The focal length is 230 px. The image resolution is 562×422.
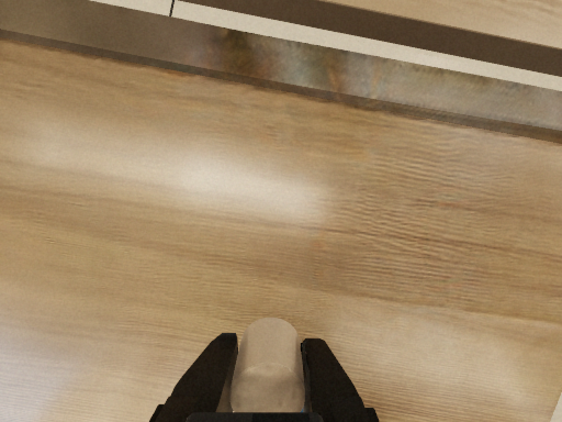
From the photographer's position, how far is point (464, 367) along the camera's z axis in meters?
0.251

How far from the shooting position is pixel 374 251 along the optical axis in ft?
0.761

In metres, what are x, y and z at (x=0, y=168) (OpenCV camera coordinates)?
(-0.262, -0.039, 0.218)

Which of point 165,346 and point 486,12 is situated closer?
point 486,12

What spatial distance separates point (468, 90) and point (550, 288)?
0.716 ft

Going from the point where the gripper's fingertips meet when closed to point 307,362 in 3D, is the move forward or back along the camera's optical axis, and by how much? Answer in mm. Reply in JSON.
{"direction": "back", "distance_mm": 22}

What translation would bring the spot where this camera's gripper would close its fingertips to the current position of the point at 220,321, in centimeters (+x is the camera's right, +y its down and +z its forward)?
(-5.8, 4.4, 12.6)

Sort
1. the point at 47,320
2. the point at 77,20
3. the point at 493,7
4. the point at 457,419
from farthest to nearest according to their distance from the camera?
the point at 457,419, the point at 47,320, the point at 77,20, the point at 493,7

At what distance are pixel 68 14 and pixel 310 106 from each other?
0.221 m

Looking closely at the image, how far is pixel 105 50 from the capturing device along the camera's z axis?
20.4 cm

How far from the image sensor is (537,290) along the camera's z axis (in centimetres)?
23.9

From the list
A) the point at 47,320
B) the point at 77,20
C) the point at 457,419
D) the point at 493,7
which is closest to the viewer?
the point at 493,7

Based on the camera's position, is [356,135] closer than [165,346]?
Yes

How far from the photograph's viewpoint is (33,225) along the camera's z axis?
22.5 cm

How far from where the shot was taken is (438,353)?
0.248m

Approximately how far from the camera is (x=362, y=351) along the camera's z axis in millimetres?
247

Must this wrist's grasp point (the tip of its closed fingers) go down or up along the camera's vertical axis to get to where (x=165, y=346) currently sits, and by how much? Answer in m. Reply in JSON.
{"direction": "down", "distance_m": 0.072}

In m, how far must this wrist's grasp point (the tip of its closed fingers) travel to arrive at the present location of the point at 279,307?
0.128

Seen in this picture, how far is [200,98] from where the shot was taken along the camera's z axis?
8.29 inches

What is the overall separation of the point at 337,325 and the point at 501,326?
17.2 centimetres

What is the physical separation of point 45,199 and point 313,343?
0.902 ft

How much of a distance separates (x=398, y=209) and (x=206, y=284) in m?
0.204

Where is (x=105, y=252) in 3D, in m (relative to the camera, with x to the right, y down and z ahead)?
(-0.172, 0.041, 0.230)

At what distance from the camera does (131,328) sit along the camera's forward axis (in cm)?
24.1

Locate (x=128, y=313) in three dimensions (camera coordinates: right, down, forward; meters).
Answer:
(-0.156, 0.105, 0.239)

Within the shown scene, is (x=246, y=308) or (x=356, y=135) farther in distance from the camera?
(x=246, y=308)

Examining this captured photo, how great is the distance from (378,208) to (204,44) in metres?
0.216
